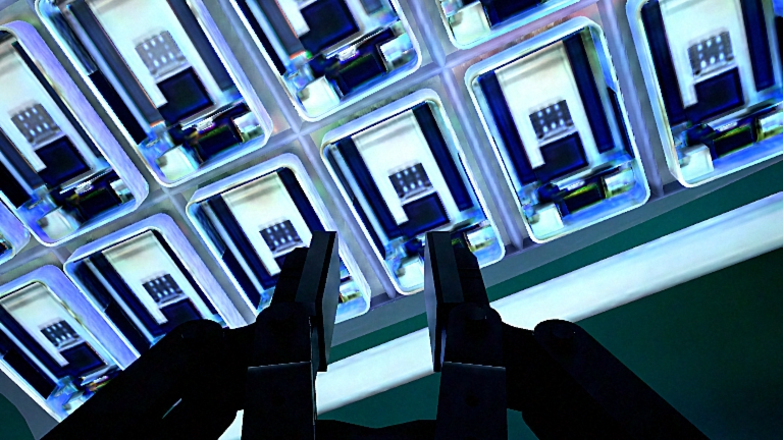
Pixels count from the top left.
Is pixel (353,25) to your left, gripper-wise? Yes
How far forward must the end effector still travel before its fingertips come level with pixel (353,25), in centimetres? 16.0 cm
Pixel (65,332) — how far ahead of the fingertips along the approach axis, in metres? 0.159 m
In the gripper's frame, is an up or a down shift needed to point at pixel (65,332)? Down
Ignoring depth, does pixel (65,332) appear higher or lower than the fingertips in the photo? Lower
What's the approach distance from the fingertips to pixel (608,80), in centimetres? 15.5 cm
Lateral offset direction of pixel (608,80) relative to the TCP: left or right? Right
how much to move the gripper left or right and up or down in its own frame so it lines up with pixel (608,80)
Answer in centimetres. 11.3 cm to the right, 1.2 cm up
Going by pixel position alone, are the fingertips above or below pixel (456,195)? Below
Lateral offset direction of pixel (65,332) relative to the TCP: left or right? Left
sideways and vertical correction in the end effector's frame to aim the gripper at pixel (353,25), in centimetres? 1.6 cm to the left, 3.8 cm up
